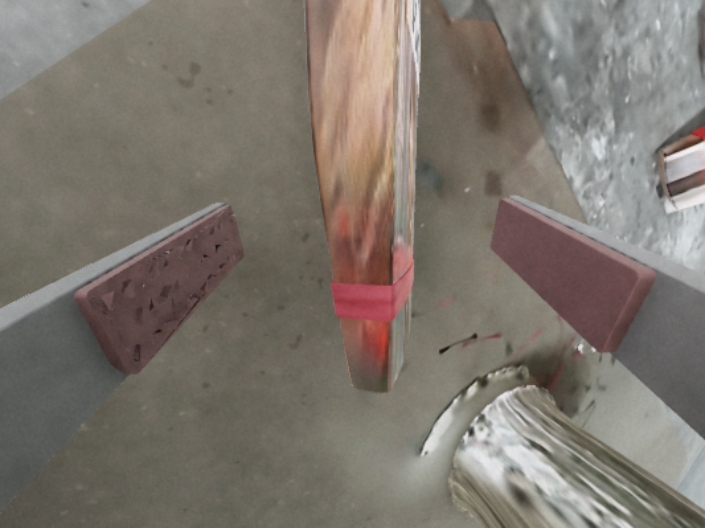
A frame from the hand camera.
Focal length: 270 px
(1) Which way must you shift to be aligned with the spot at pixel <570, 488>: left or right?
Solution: Right.
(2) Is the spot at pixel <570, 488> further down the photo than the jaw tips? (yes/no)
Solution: Yes.
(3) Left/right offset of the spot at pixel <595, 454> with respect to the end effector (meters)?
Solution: Right: 0.238 meters.
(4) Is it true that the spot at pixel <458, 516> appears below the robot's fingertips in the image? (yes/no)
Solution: Yes.
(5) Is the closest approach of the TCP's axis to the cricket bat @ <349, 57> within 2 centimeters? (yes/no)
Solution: No.
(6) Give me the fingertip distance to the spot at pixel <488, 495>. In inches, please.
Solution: 14.7 inches.
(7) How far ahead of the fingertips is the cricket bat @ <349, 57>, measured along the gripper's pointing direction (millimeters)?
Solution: 46 millimeters.
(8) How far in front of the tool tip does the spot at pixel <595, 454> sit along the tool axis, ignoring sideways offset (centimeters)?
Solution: 5.5 centimeters.
